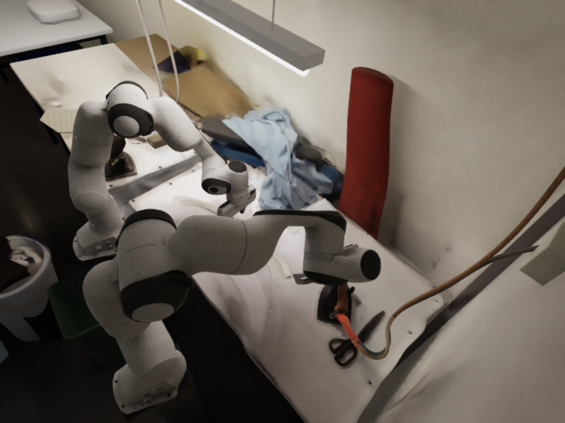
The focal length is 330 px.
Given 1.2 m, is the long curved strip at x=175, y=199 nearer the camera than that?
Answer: No.
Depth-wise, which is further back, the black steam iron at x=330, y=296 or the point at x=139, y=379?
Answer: The black steam iron at x=330, y=296.
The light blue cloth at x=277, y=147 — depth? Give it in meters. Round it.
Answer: 1.6 m.
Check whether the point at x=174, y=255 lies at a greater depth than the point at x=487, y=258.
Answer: No.
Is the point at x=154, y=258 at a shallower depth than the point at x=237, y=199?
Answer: Yes.
